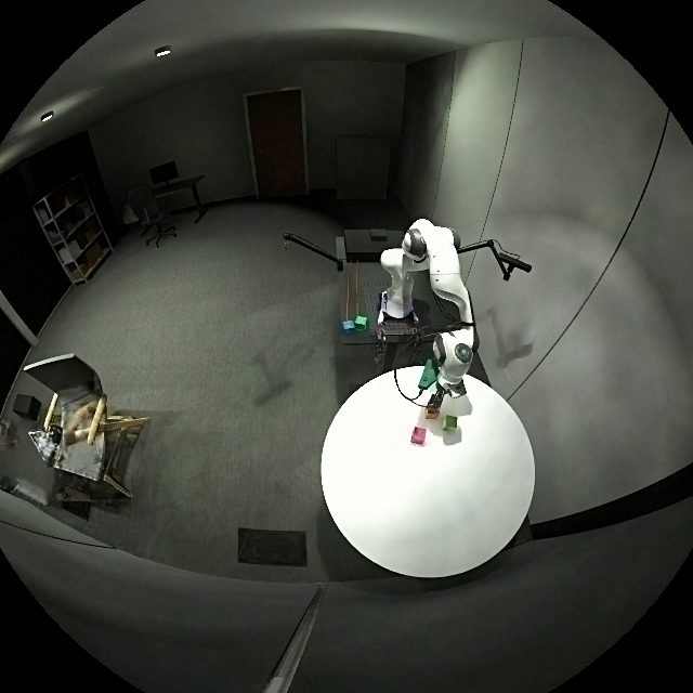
depth excess of the spot at x=242, y=467 over the spot at x=297, y=633 - 1.22 m.
depth excess of the spot at x=201, y=468 over the spot at x=394, y=264 - 0.45 m.
depth excess of the spot at x=316, y=362 over the spot at x=335, y=455 - 1.21 m.
direct distance the spot at x=316, y=362–the spot at x=394, y=264 - 1.28 m.
measured depth of the spot at x=475, y=334 - 0.94 m.
distance from the spot at x=475, y=334 to the spot at x=242, y=467 - 1.69 m.
